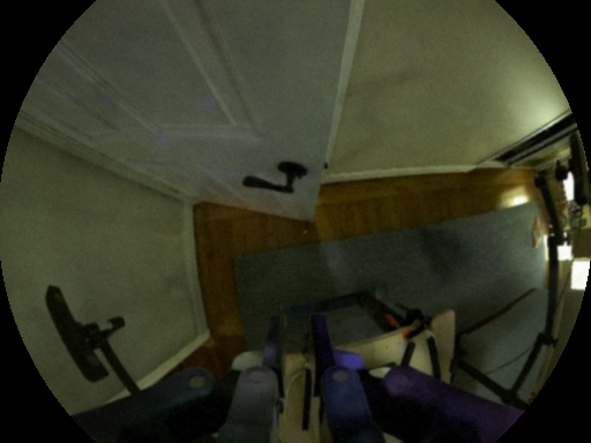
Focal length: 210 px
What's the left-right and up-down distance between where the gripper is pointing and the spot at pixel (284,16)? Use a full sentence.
Aiming the tool tip at the spot at pixel (284,16) without moving forward requires 9mm left and 204mm up.

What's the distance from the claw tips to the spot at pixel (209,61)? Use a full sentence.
Right now, the spot at pixel (209,61) is 247mm from the gripper tips.

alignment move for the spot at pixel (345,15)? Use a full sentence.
Lining up the fingers on the spot at pixel (345,15) means moving them 33mm right and 197mm up.

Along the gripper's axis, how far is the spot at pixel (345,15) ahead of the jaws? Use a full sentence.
Along the gripper's pointing direction, the spot at pixel (345,15) lies ahead of the fingertips by 15mm.

